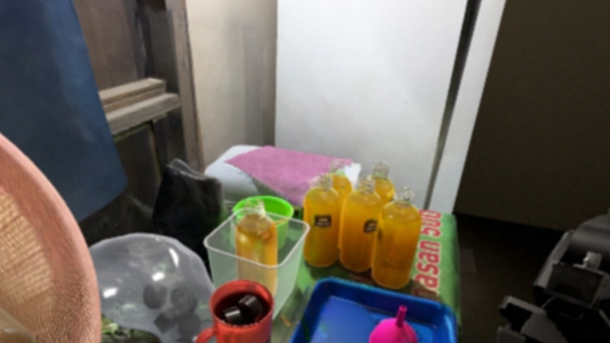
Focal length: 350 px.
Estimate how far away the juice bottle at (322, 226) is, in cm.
61.0
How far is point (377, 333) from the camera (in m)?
0.467
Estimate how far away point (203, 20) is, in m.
0.853
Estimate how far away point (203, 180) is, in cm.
55.2
